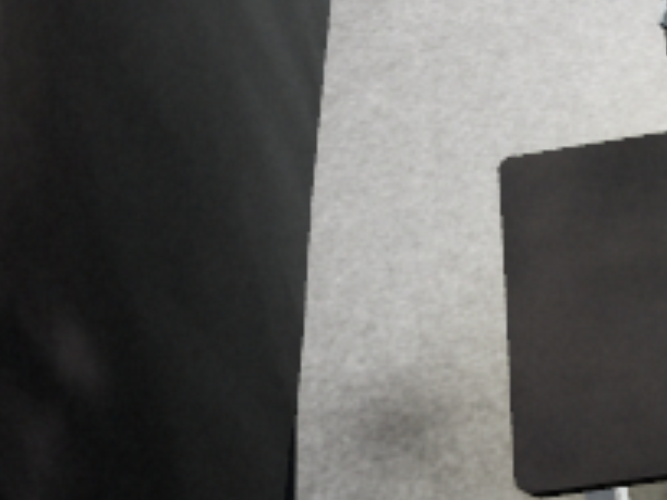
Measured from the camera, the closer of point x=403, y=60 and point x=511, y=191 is point x=511, y=191.
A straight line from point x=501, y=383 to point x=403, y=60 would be 3.4 feet long.
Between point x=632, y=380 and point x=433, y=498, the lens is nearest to point x=632, y=380.
